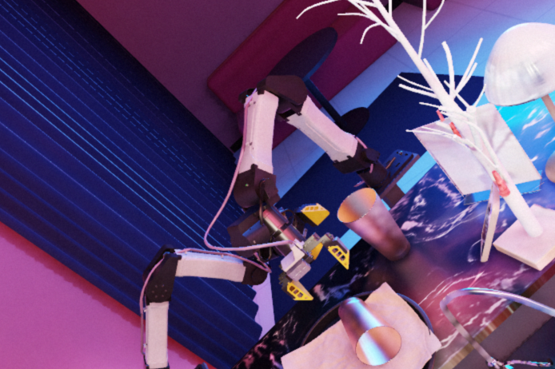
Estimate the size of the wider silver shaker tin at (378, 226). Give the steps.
Real size ≈ 18.0 cm
Edges: (348, 196), (406, 254)
Apparent size = √((406 - 348)² + (254 - 196)²) = 82 px
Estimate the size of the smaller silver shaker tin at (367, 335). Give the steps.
Real size ≈ 14.2 cm
Edges: (338, 310), (393, 358)
Apparent size = √((393 - 338)² + (358 - 310)²) = 73 px
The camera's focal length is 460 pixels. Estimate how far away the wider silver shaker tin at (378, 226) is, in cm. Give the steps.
Distance from the camera = focal length · real size / apparent size = 460 · 18.0 / 82 = 101.0 cm
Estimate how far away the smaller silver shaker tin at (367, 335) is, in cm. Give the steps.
Distance from the camera = focal length · real size / apparent size = 460 · 14.2 / 73 = 89.5 cm
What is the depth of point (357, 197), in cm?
100.9
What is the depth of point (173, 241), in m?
2.80
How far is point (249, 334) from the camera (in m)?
2.88
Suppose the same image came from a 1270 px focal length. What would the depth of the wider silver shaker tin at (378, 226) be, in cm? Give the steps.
Distance from the camera = focal length · real size / apparent size = 1270 · 18.0 / 82 = 278.8 cm
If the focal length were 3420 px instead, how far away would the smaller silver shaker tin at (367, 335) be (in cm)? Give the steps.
Distance from the camera = focal length · real size / apparent size = 3420 · 14.2 / 73 = 665.3 cm
